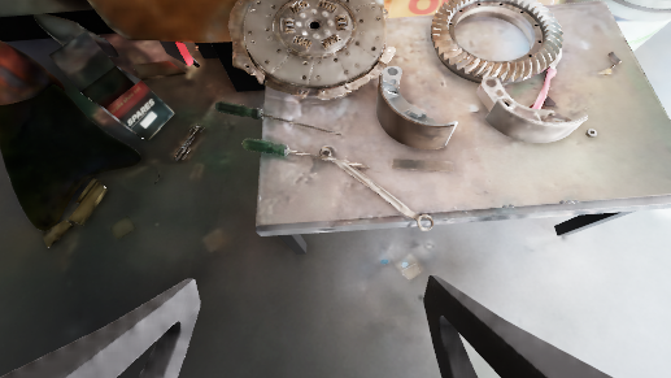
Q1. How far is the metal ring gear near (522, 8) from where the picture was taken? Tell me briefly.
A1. Looks like 673 mm.

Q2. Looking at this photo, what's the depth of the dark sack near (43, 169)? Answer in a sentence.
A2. It's roughly 963 mm from the lens.

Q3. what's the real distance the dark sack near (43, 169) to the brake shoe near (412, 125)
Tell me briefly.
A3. roughly 1219 mm

